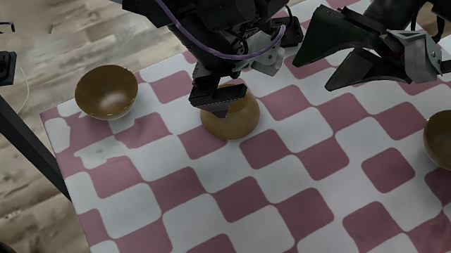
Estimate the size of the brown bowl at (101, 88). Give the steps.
True span ≈ 12.1 cm
Edges: (74, 92), (137, 92)
Span in pixels = 137 - 74 = 63 px
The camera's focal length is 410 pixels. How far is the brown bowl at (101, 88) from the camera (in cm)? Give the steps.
Depth = focal length * true span / span in pixels = 410 * 12.1 / 63 = 78.7 cm
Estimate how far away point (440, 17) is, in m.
0.52
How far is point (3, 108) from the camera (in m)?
0.96
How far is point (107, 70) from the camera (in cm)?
81.0
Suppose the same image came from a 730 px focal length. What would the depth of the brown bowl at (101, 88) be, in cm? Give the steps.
Depth = focal length * true span / span in pixels = 730 * 12.1 / 63 = 140.2 cm
